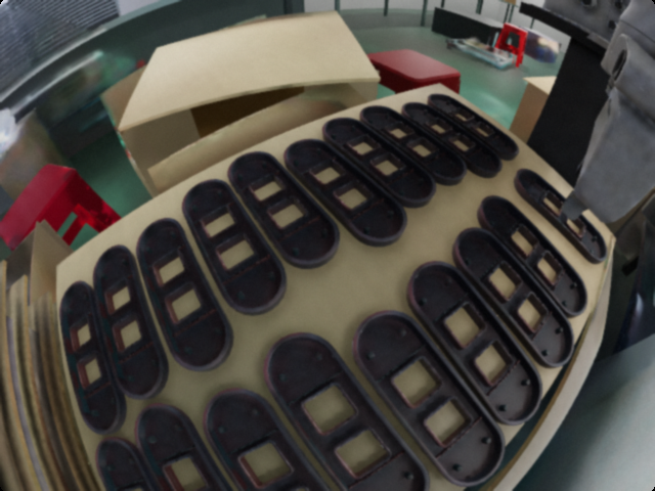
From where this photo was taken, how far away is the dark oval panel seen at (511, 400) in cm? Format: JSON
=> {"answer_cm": 14}
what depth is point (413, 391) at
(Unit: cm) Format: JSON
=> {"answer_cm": 16}
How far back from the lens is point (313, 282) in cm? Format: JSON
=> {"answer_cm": 20}
